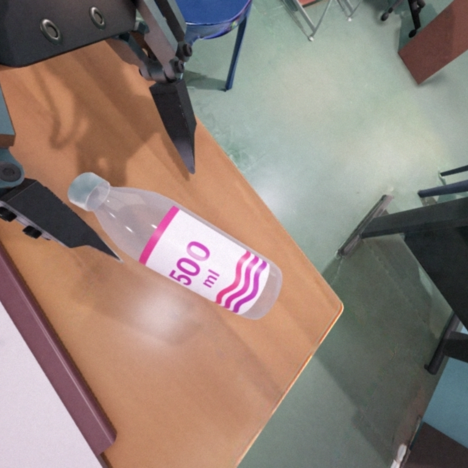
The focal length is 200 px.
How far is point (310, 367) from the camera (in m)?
1.030
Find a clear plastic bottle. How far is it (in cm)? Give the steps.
Position in the image: (161, 217)
Edges: (92, 191), (274, 303)
Size in the image = √((274 - 92)² + (303 - 191)²) = 214 px
Actual size ≈ 17.5 cm
Depth = focal length × actual size / size in the image = 200 × 17.5 / 214 = 16.4 cm
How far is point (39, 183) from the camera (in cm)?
6.7
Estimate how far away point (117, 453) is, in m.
0.172
